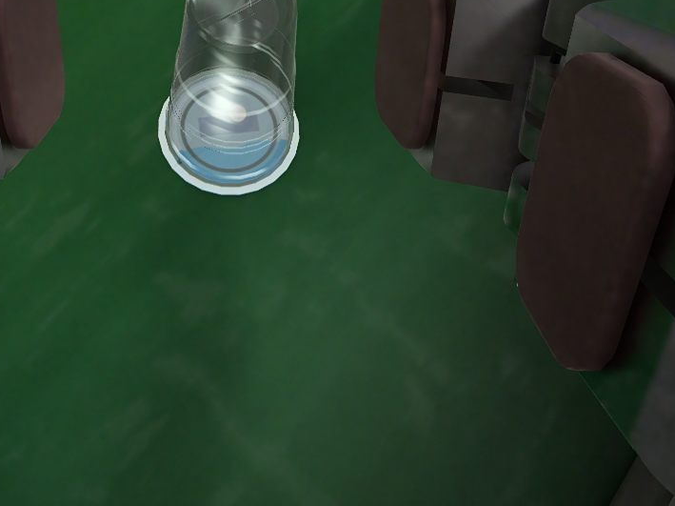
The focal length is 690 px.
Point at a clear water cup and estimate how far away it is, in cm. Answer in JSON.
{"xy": [226, 124], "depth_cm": 25.4}
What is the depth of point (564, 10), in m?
0.09
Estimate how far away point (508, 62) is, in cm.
10.4
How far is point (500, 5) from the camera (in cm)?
10.2
